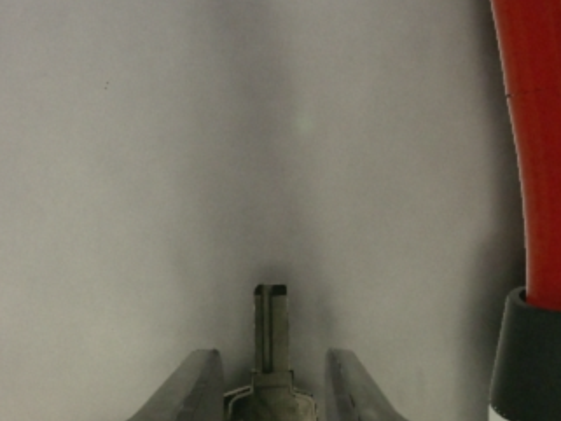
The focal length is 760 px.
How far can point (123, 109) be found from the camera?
149 millimetres

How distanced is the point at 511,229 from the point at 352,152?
36 millimetres

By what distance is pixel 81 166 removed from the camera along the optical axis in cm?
15.1

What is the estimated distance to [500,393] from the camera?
0.141 meters

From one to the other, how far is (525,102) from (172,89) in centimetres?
6.6

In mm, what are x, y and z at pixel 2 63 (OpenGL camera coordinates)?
(-54, 28, -148)

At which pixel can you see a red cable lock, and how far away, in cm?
(532,397), 13.4 cm

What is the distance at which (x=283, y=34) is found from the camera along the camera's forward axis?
14.5 centimetres

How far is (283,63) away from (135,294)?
0.183 feet

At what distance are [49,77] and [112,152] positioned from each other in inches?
0.73

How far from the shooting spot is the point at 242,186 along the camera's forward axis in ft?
0.495

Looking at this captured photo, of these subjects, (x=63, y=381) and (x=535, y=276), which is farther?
(x=63, y=381)

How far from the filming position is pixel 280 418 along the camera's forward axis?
6.18 inches

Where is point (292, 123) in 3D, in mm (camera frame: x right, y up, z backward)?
(2, 17, -148)

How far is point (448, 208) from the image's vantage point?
0.151 metres

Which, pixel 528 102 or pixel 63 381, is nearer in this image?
pixel 528 102

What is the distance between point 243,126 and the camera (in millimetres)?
149
